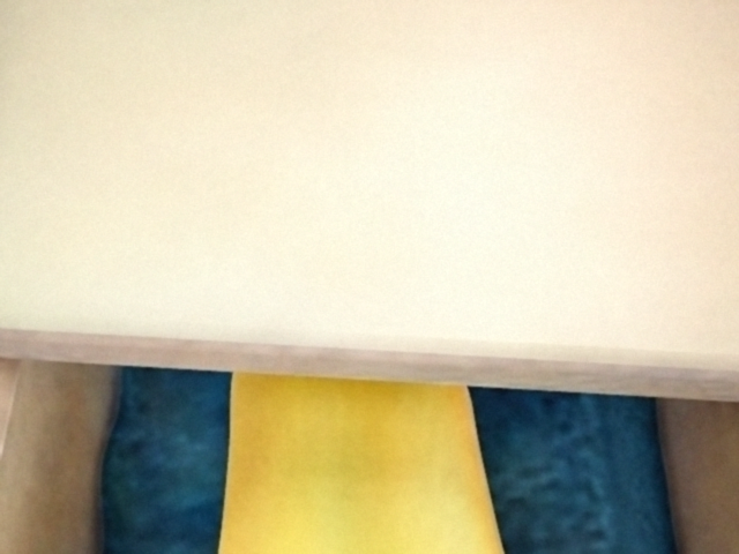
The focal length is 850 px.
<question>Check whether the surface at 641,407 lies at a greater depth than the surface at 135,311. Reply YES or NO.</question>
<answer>YES</answer>
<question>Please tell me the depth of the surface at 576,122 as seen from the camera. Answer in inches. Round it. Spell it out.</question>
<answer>four inches</answer>
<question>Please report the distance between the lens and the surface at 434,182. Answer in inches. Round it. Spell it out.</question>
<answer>four inches</answer>
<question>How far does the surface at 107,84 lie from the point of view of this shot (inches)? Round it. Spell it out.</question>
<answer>five inches</answer>
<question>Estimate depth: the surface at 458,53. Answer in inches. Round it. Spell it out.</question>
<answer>five inches</answer>
